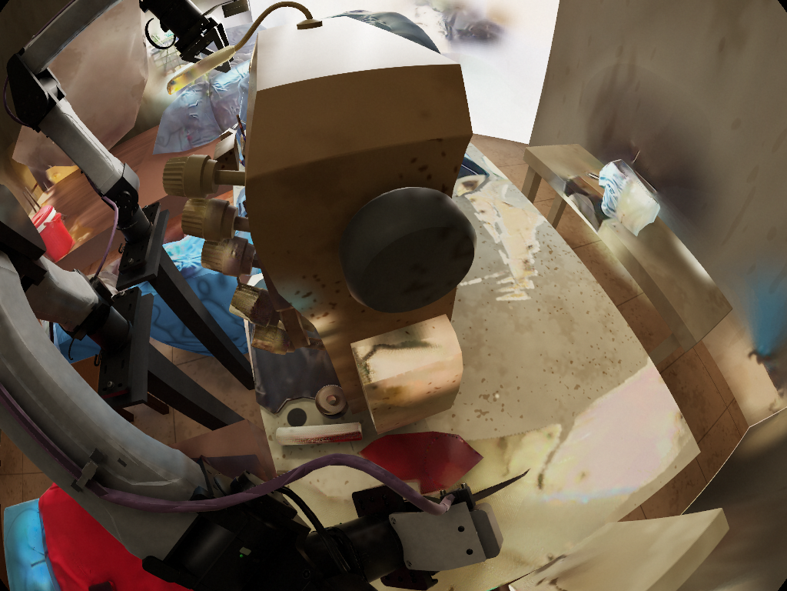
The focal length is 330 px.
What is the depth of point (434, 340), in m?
0.27
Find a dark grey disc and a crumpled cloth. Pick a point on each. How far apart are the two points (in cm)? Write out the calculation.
Dark grey disc: pixel (380, 240), depth ≈ 15.1 cm
Crumpled cloth: pixel (625, 205), depth ≈ 89.4 cm
Gap in the image plane ≈ 82.4 cm
Depth gap = 89.4 - 15.1 = 74.3 cm
Straight-line distance = sqrt(gap in the image plane^2 + depth gap^2) = sqrt(82.4^2 + 74.3^2) = 111.0 cm
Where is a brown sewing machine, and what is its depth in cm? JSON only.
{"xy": [348, 107], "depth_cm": 14.2}
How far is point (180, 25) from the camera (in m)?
0.32
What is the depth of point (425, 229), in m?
0.15
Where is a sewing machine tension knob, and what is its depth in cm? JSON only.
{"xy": [201, 170], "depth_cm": 17.5}
